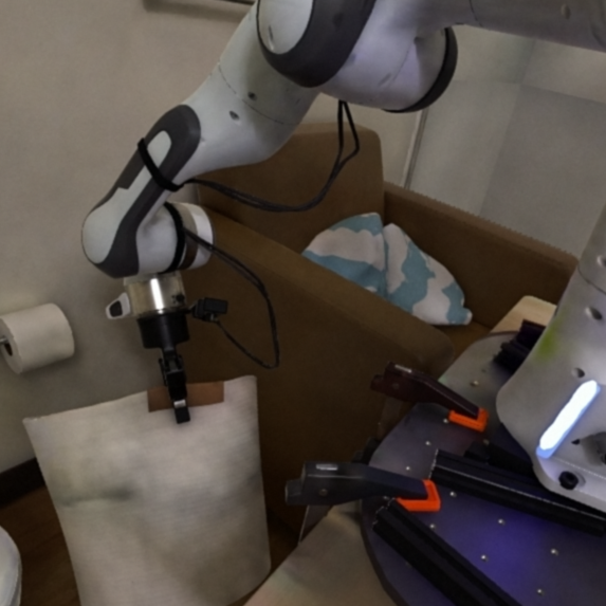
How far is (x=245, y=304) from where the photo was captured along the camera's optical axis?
1.067 metres

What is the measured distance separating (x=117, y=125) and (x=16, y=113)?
0.189 m

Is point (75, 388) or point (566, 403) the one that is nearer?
point (566, 403)

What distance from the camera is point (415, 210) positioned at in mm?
1501

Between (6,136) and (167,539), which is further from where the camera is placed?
(6,136)

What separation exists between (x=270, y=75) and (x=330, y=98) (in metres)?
1.009

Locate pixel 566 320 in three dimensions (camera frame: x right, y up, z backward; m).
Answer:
(0.201, -0.014, -0.388)

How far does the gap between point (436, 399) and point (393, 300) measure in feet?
2.806

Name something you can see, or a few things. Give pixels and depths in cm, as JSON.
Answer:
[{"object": "white toilet paper roll", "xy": [40, 327], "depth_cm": 102.9}, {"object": "white basket", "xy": [189, 534], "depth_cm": 81.9}]

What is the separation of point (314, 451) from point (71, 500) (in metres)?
0.448

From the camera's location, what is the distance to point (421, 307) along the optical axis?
1.316 metres

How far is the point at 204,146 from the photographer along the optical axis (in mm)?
598

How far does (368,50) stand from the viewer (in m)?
0.449

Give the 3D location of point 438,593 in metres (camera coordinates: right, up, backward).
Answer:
(0.089, -0.190, -0.324)

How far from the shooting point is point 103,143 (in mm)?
1081

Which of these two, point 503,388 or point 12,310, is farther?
point 12,310

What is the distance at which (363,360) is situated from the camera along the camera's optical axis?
34.65 inches

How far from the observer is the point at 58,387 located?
48.84 inches
